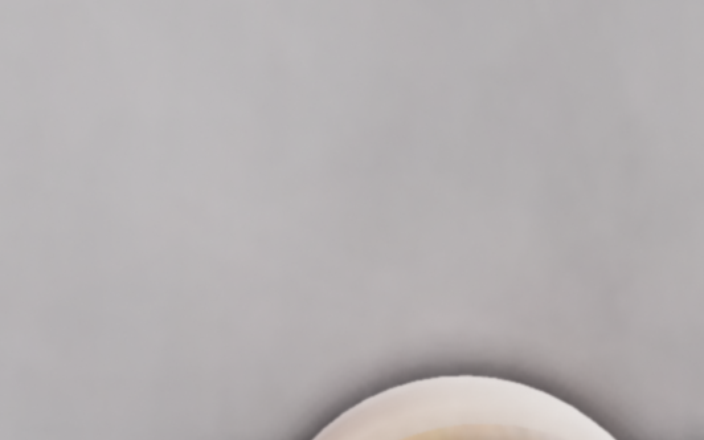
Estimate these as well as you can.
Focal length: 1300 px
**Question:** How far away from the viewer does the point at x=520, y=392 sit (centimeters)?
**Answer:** Around 8.0 cm.

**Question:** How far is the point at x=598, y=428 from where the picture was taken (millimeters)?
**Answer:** I'd estimate 81 mm.

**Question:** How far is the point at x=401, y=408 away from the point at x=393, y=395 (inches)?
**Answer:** Around 0.1 in.

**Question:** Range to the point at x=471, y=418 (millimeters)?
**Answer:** It's about 76 mm away.

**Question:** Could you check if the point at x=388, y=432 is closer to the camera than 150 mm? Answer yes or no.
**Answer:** Yes.

